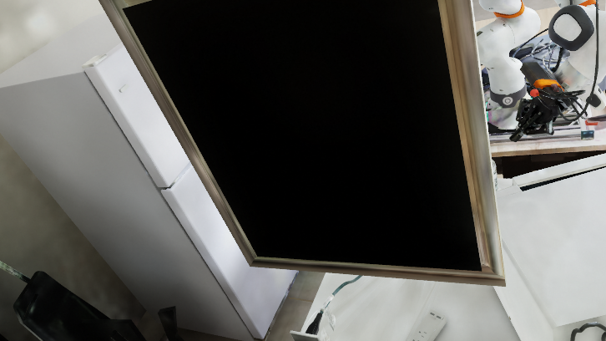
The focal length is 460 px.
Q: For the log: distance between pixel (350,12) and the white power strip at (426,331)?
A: 94 centimeters
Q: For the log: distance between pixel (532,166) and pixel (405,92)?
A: 135 centimeters
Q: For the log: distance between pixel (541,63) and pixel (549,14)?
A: 76 centimeters
